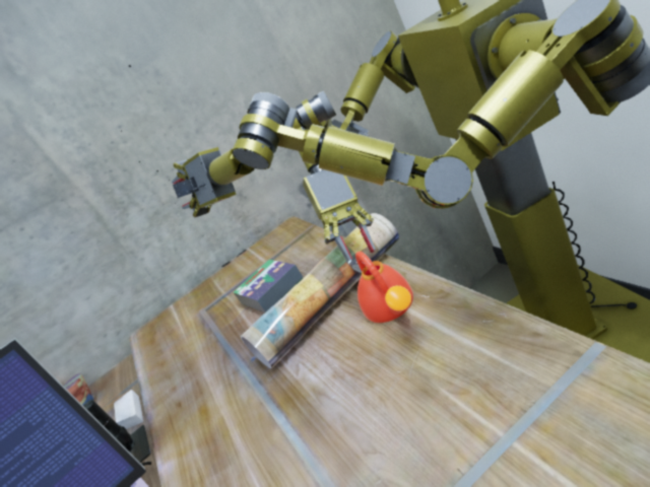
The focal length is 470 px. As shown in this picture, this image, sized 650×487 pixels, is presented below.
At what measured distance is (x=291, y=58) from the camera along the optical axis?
5.623 feet

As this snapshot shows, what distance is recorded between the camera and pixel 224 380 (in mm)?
1148

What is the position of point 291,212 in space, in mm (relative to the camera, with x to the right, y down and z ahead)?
(-130, -122, 1840)

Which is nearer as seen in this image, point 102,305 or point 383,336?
point 383,336

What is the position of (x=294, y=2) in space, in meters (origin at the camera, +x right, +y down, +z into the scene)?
(-0.111, -0.862, 1.676)

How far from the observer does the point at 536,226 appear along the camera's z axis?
1254 millimetres

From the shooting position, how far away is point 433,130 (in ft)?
6.741

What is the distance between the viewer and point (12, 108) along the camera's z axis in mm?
1379

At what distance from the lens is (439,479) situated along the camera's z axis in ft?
2.247

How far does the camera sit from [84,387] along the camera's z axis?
58.23 inches

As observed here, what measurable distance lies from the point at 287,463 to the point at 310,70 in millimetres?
1384

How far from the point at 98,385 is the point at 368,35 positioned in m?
1.613

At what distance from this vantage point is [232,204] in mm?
1728

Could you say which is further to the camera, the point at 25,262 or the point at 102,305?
the point at 102,305

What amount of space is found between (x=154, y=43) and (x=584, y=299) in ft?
5.096

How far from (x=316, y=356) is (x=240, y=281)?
59.8cm

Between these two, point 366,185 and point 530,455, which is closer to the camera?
point 530,455
